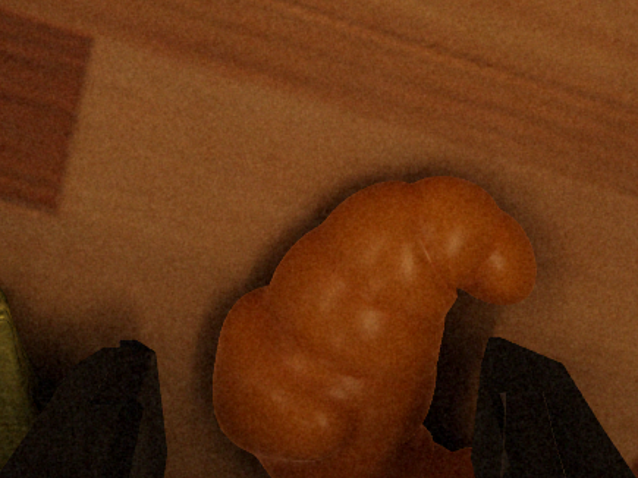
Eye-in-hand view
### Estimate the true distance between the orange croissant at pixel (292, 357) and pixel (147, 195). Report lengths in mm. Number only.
34

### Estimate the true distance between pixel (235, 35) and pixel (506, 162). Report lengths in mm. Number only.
44

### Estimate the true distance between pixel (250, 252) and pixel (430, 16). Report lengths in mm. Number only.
47

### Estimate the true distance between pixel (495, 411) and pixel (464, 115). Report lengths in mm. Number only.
43

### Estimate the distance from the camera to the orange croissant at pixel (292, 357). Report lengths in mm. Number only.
150

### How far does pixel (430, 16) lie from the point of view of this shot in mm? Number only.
144

